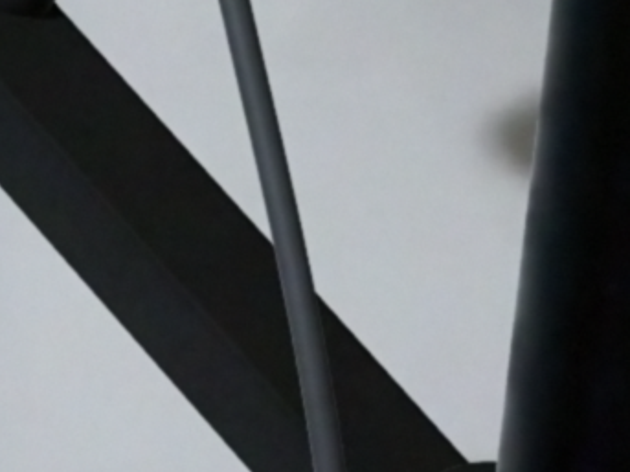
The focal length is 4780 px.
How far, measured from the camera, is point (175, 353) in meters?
0.688

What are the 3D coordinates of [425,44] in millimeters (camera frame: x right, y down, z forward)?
(22, -39, 966)

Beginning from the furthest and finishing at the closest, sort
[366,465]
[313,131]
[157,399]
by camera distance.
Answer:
[313,131], [157,399], [366,465]

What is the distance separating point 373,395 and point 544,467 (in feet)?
0.507

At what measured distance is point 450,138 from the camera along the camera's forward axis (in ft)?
3.090

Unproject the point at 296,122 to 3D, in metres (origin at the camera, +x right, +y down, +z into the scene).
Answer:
(-0.004, -0.022, 0.942)

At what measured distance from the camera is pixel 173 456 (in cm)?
86.1

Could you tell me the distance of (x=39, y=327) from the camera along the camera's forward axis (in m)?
0.886

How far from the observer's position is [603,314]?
0.508 m

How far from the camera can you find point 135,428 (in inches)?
34.10

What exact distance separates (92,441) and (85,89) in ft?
0.571

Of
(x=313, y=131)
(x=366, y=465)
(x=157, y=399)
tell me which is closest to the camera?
(x=366, y=465)

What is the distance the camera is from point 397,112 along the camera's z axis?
947 mm

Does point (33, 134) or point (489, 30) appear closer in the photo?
point (33, 134)

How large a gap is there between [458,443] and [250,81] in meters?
0.270

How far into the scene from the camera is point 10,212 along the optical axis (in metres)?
0.913

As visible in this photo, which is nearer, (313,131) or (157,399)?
(157,399)

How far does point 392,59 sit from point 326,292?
3.02 inches

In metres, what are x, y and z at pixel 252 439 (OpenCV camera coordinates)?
(-0.009, 0.029, 0.683)

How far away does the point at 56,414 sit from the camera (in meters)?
0.868

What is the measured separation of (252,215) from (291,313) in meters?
0.313

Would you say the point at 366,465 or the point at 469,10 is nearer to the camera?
the point at 366,465

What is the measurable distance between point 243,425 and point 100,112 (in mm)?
51
